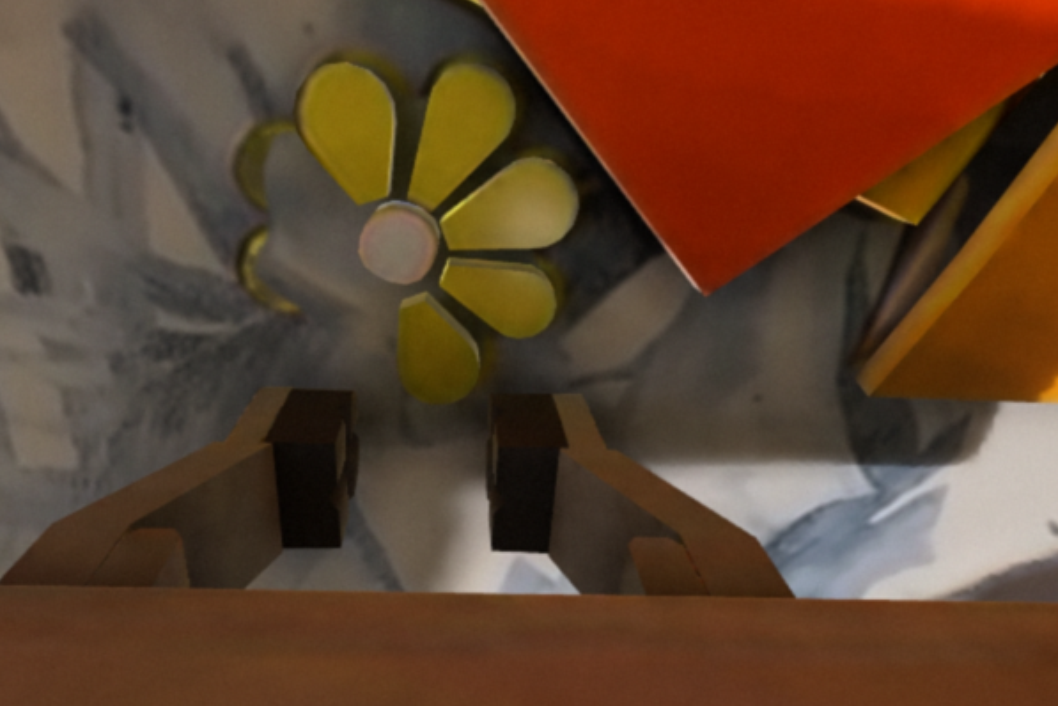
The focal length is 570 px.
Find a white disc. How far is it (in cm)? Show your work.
Location: (399, 252)
Endpoints: (365, 224), (434, 259)
Span in the image = sqrt((434 - 365)**2 + (259 - 224)**2) = 77 px
Real span ~ 1.1 cm
Depth = focal length * real span / span in the image = 570 * 1.1 / 77 = 8.1 cm
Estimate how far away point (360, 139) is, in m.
0.080
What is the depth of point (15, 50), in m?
0.081
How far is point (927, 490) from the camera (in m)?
0.103
